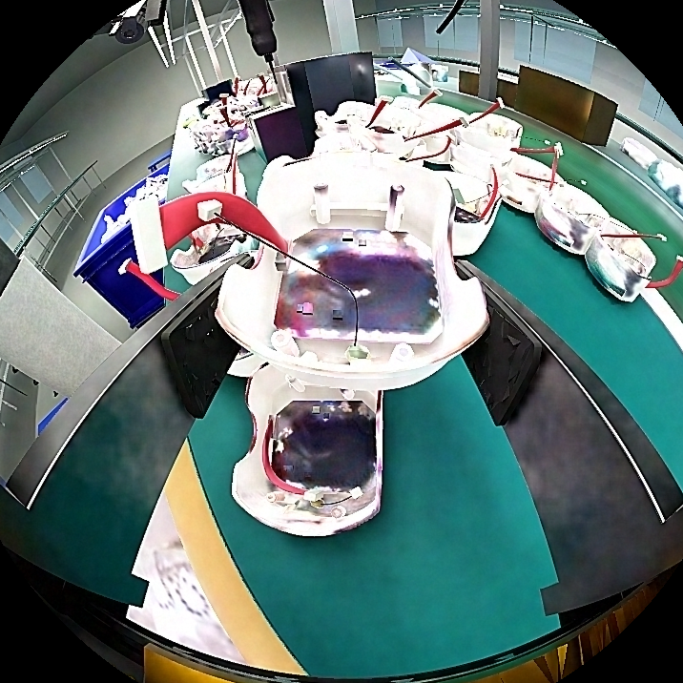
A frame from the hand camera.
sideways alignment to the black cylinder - Left by 11.8 cm.
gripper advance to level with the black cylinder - 29.9 cm.
